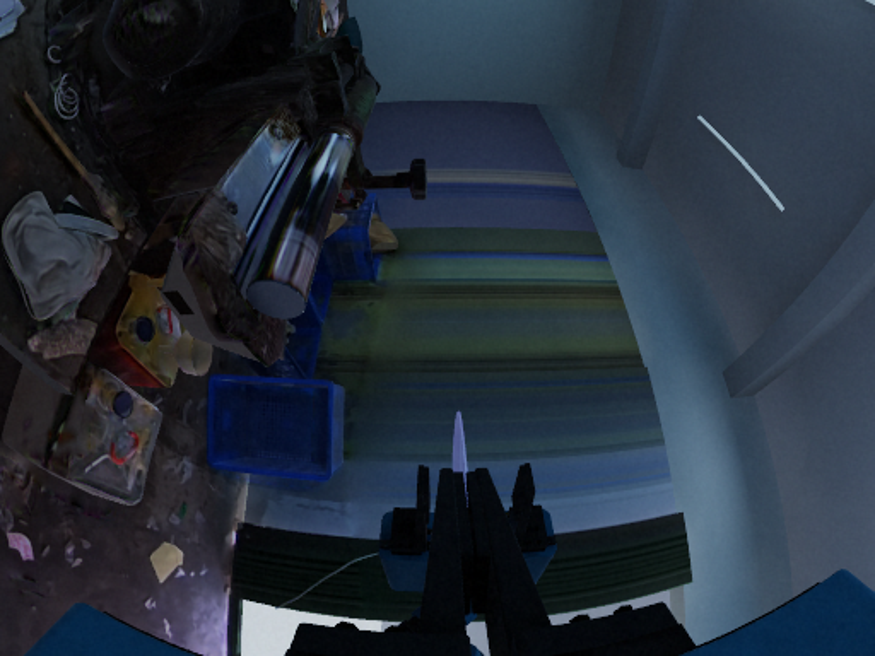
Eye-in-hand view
Distance the end effector must still advance to draw even with the crumpled cloth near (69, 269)?
99 mm

sideways and vertical correction to aim the gripper at the crumpled cloth?
left 306 mm / up 92 mm

